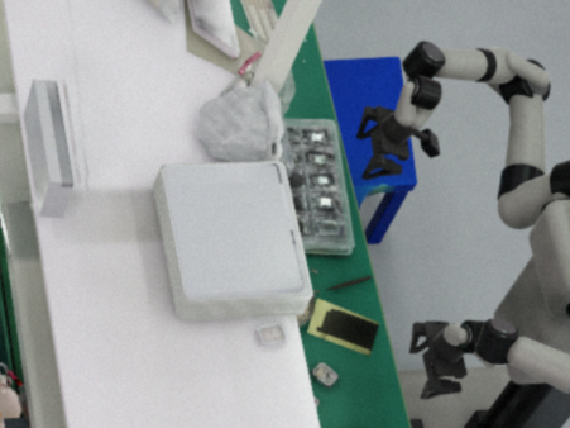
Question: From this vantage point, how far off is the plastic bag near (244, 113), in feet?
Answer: 12.2

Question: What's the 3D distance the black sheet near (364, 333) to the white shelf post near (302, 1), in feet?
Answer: 2.7

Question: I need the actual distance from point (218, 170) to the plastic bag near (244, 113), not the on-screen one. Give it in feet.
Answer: 0.4

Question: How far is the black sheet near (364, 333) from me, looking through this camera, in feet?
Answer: 13.5

